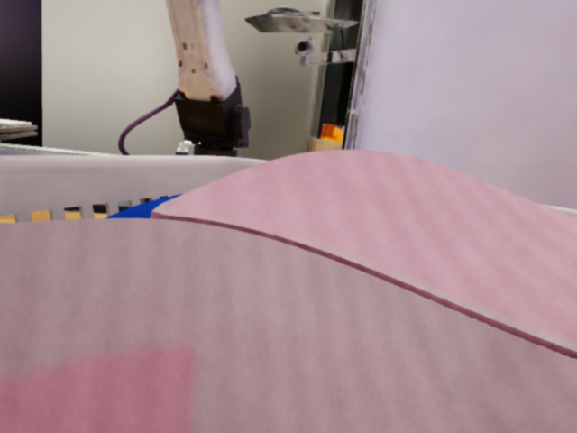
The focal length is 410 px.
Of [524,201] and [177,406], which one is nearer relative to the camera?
[177,406]

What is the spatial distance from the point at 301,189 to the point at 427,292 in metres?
0.04

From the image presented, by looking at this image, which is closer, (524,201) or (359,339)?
(359,339)

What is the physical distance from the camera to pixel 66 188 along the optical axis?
0.13 meters

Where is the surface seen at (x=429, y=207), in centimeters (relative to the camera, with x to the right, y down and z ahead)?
(4.3, -0.3, 12.3)

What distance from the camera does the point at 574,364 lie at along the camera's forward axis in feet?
0.27

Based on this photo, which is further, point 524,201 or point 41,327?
point 524,201

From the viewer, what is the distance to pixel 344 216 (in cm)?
10.7

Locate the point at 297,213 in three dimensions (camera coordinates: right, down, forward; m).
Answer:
(0.002, -0.001, 0.102)

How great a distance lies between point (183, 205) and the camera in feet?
0.30

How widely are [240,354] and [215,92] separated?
0.45 m

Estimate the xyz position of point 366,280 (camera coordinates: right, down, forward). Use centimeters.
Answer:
(1.8, 1.5, 9.5)

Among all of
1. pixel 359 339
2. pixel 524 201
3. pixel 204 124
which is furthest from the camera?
pixel 204 124

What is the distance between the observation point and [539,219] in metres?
0.13

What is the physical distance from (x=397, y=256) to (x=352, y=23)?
1.01m

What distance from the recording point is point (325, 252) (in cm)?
9.6

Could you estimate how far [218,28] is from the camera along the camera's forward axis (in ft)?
1.57

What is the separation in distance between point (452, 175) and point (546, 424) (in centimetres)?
8.4

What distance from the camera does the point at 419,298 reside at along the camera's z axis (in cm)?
9.3

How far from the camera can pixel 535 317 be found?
0.299 ft

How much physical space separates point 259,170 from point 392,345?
54mm

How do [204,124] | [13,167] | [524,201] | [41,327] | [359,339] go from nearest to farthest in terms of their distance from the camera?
[41,327] < [359,339] < [13,167] < [524,201] < [204,124]

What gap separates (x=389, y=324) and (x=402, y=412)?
0.02m
